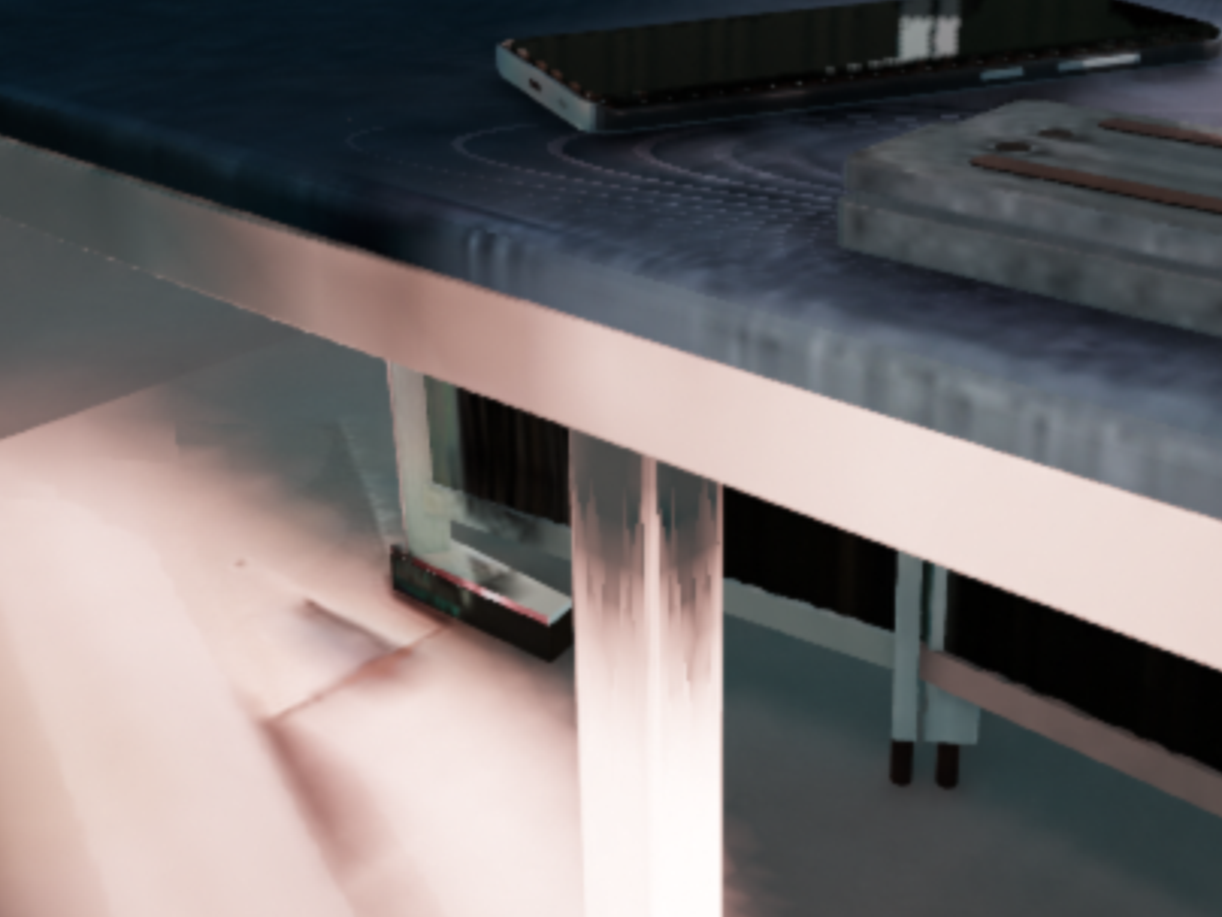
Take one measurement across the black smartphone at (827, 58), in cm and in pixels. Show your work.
Physical size: about 16.5 cm
Endpoints: (520, 90), (1197, 20)
Apparent size = sqrt((1197 - 520)^2 + (90 - 20)^2) = 681 px
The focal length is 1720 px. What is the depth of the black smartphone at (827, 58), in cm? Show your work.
Distance = focal length * physical size / apparent size = 1720 * 16.5 / 681 = 41.7 cm
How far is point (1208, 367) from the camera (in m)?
0.240
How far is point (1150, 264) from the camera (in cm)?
25.4
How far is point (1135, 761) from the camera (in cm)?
122.3
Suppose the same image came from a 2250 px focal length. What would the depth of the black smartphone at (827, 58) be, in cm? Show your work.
Distance = focal length * physical size / apparent size = 2250 * 16.5 / 681 = 54.5 cm
